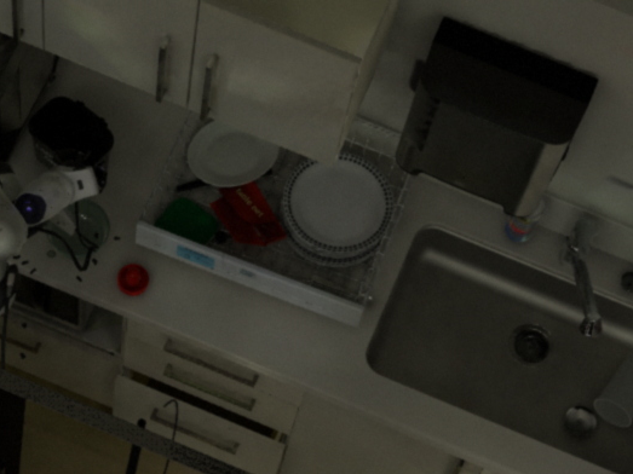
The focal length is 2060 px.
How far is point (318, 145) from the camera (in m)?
4.408
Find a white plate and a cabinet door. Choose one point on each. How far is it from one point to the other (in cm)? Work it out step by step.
White plate: at (331, 208), depth: about 488.6 cm
Cabinet door: at (251, 50), depth: about 416.9 cm
Difference across the image: about 35.0 cm
Depth difference = 488.6 - 416.9 = 71.7 cm
Straight-line distance = sqrt(difference across the image^2 + depth difference^2) = sqrt(35.0^2 + 71.7^2) = 79.8 cm
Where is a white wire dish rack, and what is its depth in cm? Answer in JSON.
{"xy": [222, 265], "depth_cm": 475.6}
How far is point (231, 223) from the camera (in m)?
4.852
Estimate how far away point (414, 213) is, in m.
4.969
